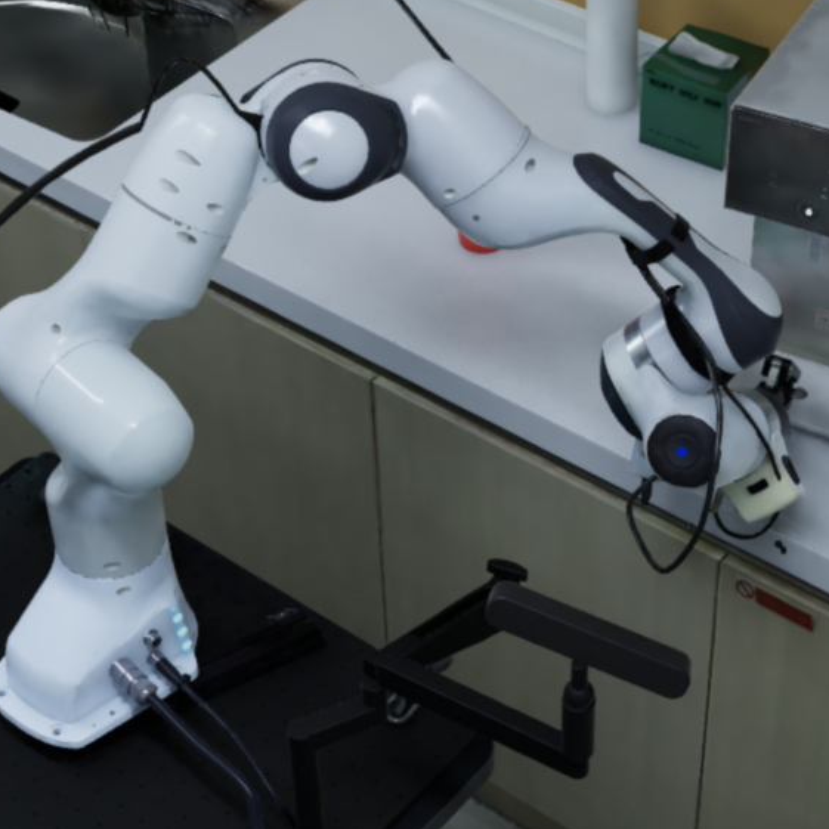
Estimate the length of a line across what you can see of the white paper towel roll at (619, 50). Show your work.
True size ≈ 6.2 cm
Edges: (587, 50), (638, 50)
Size in the image = 638 - 587 = 51 px
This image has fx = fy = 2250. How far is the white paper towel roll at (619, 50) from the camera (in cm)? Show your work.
Depth = focal length × true size / size in the image = 2250 × 6.2 / 51 = 273.5 cm
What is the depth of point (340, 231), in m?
2.655
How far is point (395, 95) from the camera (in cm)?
198.6
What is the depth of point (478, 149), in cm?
198.5
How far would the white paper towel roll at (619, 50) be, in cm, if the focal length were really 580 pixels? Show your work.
Depth = focal length × true size / size in the image = 580 × 6.2 / 51 = 70.5 cm
